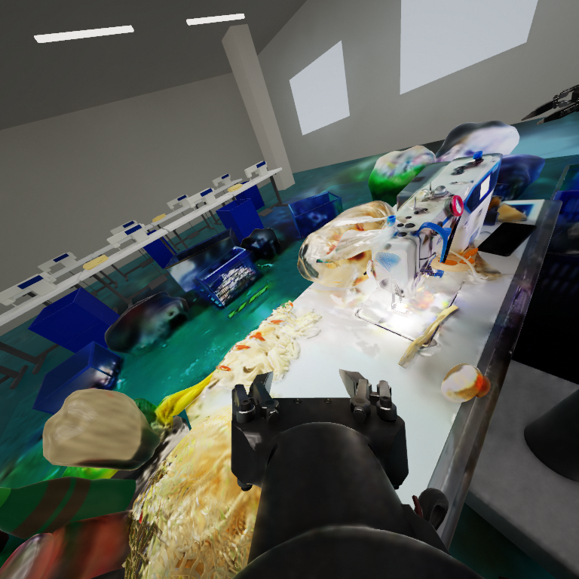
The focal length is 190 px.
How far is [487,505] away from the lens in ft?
1.641

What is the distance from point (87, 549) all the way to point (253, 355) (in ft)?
1.233

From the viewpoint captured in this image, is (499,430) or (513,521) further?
(499,430)

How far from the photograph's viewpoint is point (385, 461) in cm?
8.3

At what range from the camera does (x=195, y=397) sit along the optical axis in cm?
51.4

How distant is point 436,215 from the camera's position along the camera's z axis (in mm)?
374

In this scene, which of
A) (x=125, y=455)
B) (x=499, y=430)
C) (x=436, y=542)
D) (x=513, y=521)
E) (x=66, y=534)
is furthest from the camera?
(x=499, y=430)

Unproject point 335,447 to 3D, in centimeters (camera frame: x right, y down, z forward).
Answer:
(1.6, 5.4, 6.4)

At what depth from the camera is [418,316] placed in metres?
0.474

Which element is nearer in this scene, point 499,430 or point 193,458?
point 193,458

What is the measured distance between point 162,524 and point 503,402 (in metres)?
0.960

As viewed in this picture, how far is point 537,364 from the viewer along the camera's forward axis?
79.7 centimetres

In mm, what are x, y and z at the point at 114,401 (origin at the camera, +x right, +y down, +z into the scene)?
(-343, 220, 370)

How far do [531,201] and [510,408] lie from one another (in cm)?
68.6

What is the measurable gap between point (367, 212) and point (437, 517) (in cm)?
69.2

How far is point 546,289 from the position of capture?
63.0 cm

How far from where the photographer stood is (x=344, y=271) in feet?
1.816
